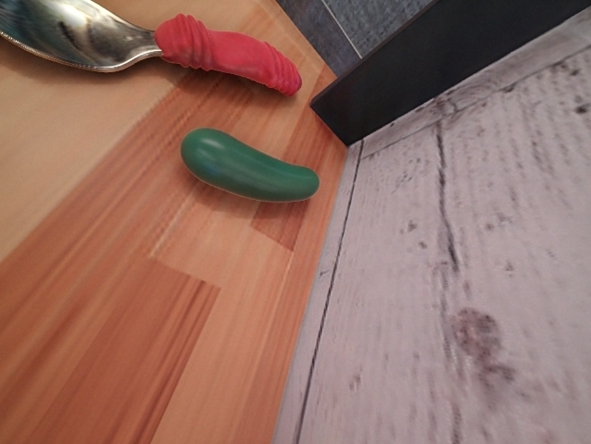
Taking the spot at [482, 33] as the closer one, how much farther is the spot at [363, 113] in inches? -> Roughly 1.9 in
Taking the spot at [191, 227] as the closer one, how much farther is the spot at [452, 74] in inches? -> Roughly 1.0 in
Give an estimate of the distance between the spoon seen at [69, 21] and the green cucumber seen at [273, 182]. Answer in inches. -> Roughly 3.6 in
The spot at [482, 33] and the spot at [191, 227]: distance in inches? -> Roughly 6.2 in
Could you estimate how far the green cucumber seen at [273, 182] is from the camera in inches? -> Roughly 3.8 in
